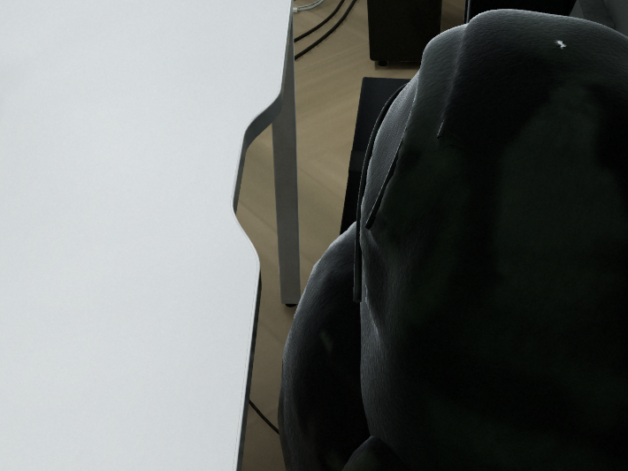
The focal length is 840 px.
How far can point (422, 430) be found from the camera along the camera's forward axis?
0.470 m

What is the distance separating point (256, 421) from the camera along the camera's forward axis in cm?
143.6

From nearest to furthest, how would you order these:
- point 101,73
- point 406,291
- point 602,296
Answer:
point 602,296 → point 406,291 → point 101,73

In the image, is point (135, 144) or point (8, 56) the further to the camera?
point (8, 56)

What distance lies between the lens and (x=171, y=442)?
1.734ft

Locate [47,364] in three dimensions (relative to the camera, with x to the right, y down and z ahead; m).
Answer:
(-0.185, 0.090, 0.579)

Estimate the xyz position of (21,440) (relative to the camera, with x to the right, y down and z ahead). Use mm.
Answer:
(-186, 130, 530)

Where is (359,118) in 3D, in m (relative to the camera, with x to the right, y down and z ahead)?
(0.065, -0.167, 1.209)

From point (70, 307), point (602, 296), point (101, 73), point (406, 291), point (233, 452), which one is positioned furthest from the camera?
point (101, 73)

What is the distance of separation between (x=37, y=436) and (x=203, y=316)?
0.469 ft

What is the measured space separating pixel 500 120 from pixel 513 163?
2.7cm

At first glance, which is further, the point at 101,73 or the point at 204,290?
the point at 101,73

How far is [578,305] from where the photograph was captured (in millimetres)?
416

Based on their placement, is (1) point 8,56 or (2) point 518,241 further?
(1) point 8,56

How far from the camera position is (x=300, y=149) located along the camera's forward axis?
2065 millimetres

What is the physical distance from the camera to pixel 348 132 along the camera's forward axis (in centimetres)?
212.4

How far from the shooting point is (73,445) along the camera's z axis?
52.7cm

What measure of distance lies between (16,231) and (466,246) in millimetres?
417

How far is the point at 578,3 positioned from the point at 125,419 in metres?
0.619

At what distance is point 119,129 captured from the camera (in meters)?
0.809

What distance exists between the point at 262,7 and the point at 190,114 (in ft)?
0.818

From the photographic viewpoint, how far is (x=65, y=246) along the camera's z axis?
26.61 inches

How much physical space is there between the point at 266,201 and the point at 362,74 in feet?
2.053
